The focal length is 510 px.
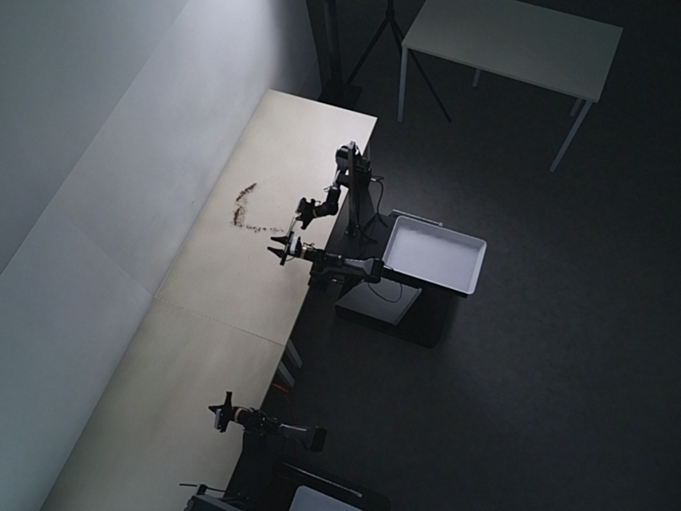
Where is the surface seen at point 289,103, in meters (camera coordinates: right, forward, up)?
(-0.299, 2.989, 0.895)

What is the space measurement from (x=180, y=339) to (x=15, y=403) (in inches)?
28.58

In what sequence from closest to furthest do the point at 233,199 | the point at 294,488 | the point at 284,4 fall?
1. the point at 294,488
2. the point at 233,199
3. the point at 284,4

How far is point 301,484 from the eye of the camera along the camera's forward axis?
2107 millimetres

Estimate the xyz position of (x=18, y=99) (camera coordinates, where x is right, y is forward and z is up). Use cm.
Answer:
(-93.3, 147.1, 45.3)

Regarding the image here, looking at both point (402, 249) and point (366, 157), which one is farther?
point (366, 157)

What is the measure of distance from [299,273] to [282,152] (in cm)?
75.2

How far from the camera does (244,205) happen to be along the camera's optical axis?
270.4 cm

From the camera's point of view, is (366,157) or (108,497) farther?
(366,157)

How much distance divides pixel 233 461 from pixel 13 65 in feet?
5.44

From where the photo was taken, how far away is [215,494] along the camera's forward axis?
2.11 metres

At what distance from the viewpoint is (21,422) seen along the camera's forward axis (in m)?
1.87

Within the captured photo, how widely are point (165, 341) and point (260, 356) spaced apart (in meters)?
0.47

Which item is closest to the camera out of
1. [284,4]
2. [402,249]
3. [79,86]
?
[79,86]

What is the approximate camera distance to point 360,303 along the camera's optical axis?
9.578 ft

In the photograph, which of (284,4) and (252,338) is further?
(284,4)

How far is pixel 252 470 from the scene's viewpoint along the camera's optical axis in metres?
2.11

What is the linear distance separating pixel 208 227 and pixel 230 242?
0.506 feet

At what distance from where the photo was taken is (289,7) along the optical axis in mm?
3001

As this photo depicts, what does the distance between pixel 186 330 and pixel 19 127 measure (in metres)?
1.20

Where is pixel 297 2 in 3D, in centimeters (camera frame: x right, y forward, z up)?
(-26.4, 308.7, 153.6)

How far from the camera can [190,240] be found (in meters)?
2.63

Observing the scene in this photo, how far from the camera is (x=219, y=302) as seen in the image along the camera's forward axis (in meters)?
2.48
